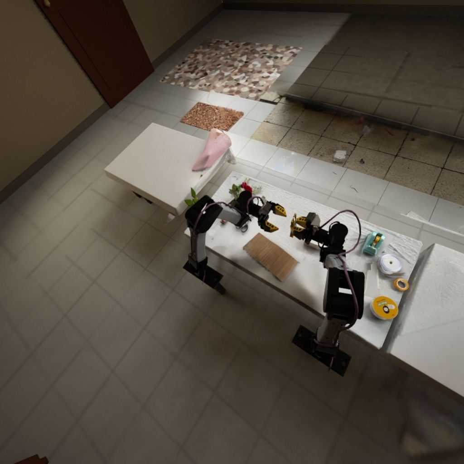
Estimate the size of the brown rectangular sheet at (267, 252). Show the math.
Physical size ≈ 25.8 cm
Edge pixels: (251, 239), (290, 271)
Size in the image = √((290 − 251)² + (271 − 239)²) = 50 px
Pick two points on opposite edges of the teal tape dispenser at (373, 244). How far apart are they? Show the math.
Physical size ≈ 10.8 cm
Edge pixels: (369, 253), (379, 232)
Size in the image = √((379 − 369)² + (253 − 232)²) = 23 px
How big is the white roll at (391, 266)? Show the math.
Physical size ≈ 8.7 cm
Edge pixels: (391, 254), (391, 274)
Size in the image = 274 − 254 = 20 px
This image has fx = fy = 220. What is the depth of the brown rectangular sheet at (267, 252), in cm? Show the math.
Distance from the camera = focal length × physical size ÷ size in the image = 220 × 25.8 ÷ 50 = 113.5 cm
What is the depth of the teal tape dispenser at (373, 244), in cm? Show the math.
Distance from the camera = focal length × physical size ÷ size in the image = 220 × 10.8 ÷ 23 = 103.3 cm
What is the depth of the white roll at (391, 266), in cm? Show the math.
Distance from the camera = focal length × physical size ÷ size in the image = 220 × 8.7 ÷ 20 = 95.7 cm
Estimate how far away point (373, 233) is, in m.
1.03
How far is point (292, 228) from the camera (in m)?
0.92
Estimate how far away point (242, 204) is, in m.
0.97
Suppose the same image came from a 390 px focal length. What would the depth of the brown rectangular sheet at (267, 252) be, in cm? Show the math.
Distance from the camera = focal length × physical size ÷ size in the image = 390 × 25.8 ÷ 50 = 201.2 cm
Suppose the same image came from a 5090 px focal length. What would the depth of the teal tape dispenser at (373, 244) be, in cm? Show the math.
Distance from the camera = focal length × physical size ÷ size in the image = 5090 × 10.8 ÷ 23 = 2390.1 cm
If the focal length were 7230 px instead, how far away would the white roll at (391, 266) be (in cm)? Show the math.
Distance from the camera = focal length × physical size ÷ size in the image = 7230 × 8.7 ÷ 20 = 3145.0 cm
